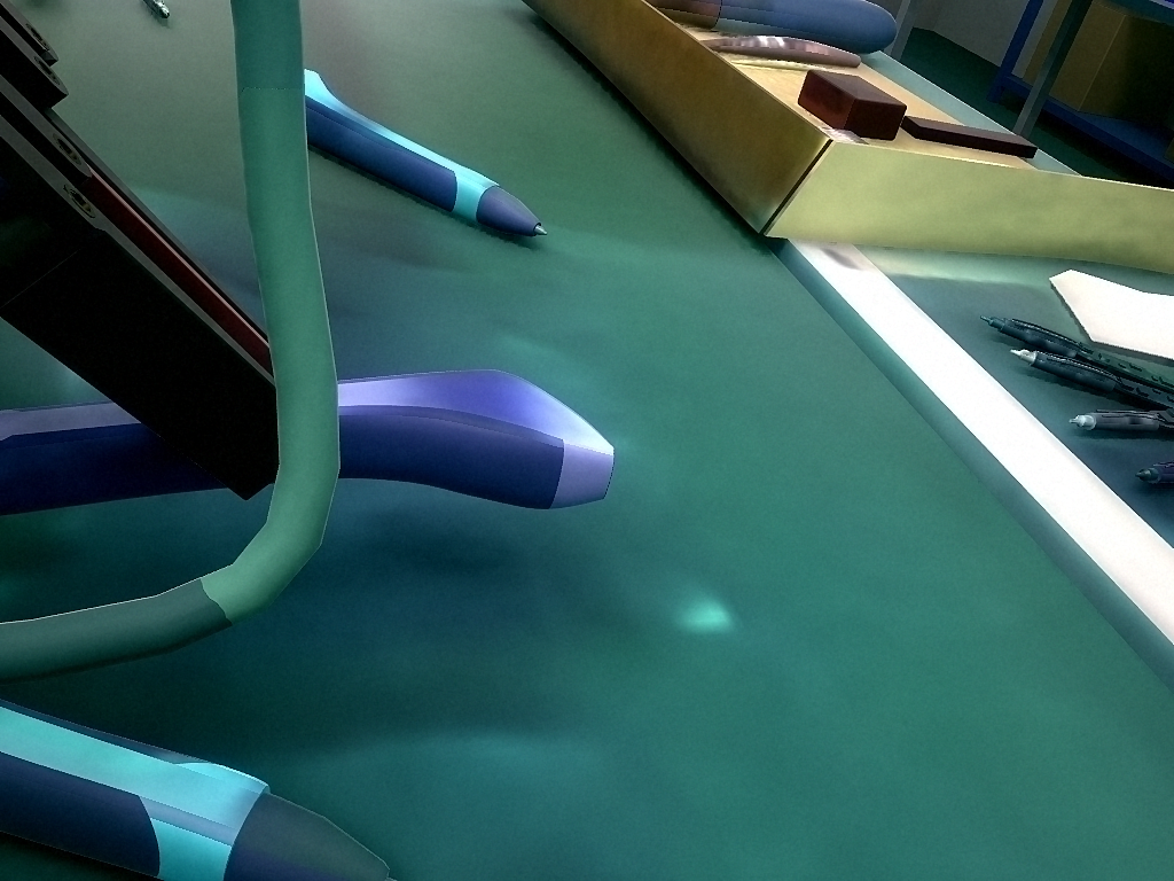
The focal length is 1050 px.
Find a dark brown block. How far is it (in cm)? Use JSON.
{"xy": [819, 90], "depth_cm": 70.8}
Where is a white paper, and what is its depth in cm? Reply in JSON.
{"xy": [1116, 303], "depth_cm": 53.4}
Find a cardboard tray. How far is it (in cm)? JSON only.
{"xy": [777, 187], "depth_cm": 50.5}
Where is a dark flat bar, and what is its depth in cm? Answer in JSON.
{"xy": [923, 125], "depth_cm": 72.9}
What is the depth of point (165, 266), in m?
0.217
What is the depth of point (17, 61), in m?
0.187
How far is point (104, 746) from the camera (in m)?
0.189
